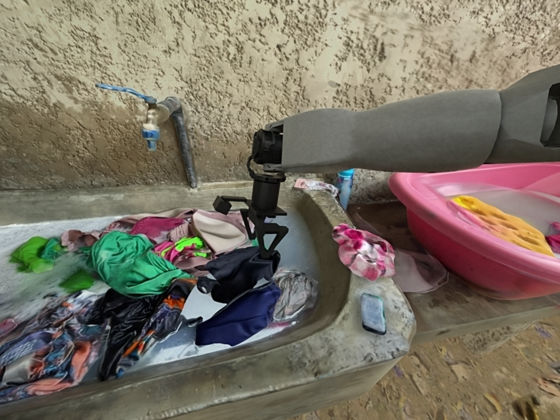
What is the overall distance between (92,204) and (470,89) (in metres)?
0.865

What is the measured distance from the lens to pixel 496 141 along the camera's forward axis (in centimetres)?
23.0

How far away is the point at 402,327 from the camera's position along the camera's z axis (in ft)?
1.023

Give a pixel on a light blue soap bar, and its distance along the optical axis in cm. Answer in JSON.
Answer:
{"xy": [372, 319], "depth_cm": 30.7}

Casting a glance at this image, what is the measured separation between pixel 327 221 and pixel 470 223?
42.0 centimetres

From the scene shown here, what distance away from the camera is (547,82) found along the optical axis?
207 mm

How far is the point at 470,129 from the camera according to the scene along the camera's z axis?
0.227 m

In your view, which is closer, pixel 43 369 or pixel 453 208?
pixel 43 369

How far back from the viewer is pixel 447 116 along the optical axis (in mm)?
234

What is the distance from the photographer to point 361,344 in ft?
0.950

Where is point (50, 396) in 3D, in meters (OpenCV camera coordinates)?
(-0.310, 0.252, 0.269)

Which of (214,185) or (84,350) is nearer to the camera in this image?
(84,350)

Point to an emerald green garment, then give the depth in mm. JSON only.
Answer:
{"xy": [138, 262], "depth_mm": 404}

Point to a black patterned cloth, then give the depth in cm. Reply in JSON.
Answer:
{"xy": [122, 348], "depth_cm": 33.1}

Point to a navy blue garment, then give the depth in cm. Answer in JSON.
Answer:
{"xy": [247, 305], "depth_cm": 34.8}

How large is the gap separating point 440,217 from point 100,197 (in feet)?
2.910

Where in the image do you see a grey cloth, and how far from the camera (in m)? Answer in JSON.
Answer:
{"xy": [295, 288], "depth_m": 0.415}

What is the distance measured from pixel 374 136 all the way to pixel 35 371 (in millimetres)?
596

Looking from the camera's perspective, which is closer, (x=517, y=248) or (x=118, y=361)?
(x=118, y=361)

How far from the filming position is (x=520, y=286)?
40.9cm

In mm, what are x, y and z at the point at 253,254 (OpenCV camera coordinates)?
(-57, 97, 434)

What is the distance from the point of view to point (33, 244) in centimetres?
49.9
